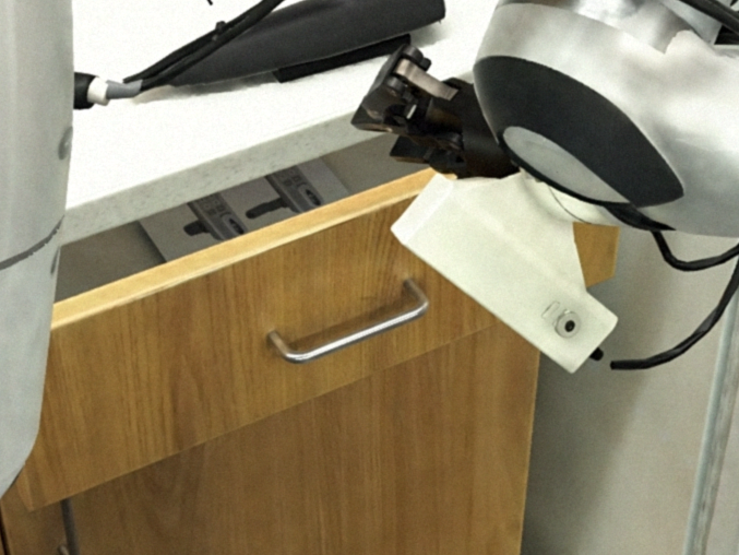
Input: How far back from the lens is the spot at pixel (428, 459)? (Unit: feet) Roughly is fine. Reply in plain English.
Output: Depth: 5 ft.
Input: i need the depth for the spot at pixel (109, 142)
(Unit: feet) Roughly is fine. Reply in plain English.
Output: Looks like 4 ft.
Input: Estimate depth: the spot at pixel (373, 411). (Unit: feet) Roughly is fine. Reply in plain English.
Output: About 5 ft.
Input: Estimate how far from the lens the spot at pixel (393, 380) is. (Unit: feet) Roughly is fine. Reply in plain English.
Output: Looks like 5 ft.
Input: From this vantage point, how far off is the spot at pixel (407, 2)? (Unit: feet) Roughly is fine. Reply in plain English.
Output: I'd say 4 ft.
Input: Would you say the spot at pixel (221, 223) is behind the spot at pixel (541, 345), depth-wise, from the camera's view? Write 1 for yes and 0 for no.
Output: 1
